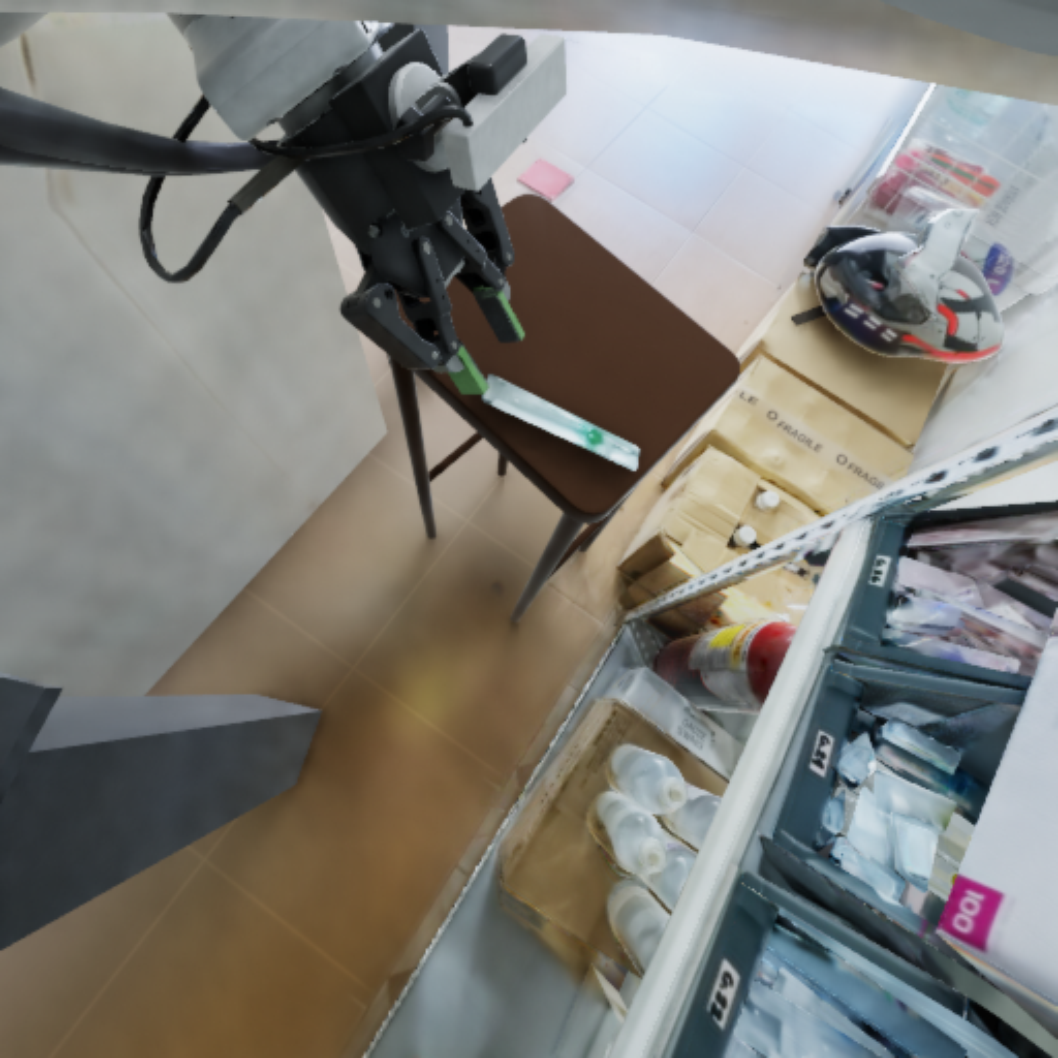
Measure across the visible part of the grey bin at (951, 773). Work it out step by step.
Physical size: about 13.3 cm
Edge pixels: (879, 917), (919, 675)
Size in the image = sqrt((919 - 879)^2 + (917 - 675)^2) = 245 px
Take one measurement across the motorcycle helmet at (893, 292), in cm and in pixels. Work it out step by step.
Physical size: about 26.2 cm
Edge pixels: (885, 231), (902, 357)
Size in the image = sqrt((902 - 885)^2 + (357 - 231)^2) = 127 px
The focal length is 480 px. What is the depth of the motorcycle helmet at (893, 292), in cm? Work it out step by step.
Depth = focal length * physical size / size in the image = 480 * 26.2 / 127 = 99.0 cm
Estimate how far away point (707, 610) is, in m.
1.04
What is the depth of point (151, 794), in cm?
46.0
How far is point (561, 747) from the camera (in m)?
0.95
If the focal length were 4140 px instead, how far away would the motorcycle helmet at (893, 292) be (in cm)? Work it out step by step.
Depth = focal length * physical size / size in the image = 4140 * 26.2 / 127 = 854.1 cm
